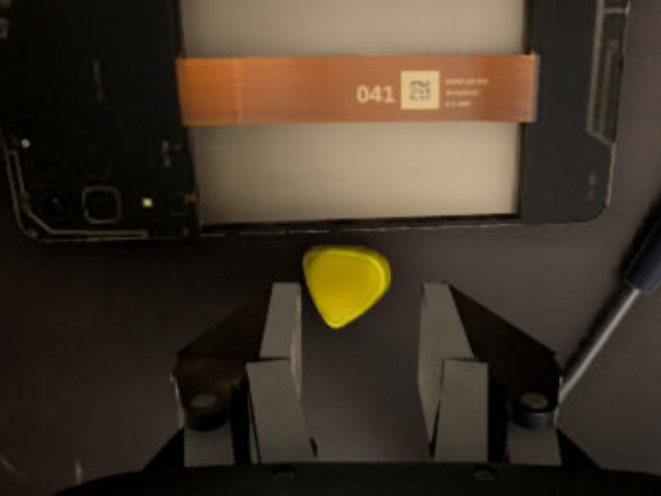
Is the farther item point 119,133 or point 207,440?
point 119,133

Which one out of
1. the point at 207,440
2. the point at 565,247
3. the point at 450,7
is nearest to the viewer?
the point at 207,440

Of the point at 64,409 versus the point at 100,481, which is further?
the point at 64,409

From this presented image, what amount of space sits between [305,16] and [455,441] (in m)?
0.12

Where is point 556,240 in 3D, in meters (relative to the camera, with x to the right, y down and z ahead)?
(0.065, -0.002, 0.214)

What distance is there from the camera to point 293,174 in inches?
8.00

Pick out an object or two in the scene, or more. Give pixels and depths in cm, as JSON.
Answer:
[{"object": "yellow pick", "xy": [338, 300], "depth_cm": 21.7}]

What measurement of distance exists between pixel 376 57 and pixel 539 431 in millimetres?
104

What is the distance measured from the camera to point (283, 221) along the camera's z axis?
0.21 m

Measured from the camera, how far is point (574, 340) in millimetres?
226

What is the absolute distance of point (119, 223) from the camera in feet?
0.67

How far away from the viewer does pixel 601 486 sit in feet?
0.29

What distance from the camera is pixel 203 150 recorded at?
0.659ft

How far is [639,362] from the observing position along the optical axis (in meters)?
0.23

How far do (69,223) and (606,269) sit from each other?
0.15m

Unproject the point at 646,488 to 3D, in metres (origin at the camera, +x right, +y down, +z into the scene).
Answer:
(0.037, 0.028, 0.088)

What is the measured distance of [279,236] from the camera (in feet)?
0.70

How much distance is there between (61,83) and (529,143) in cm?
12.1
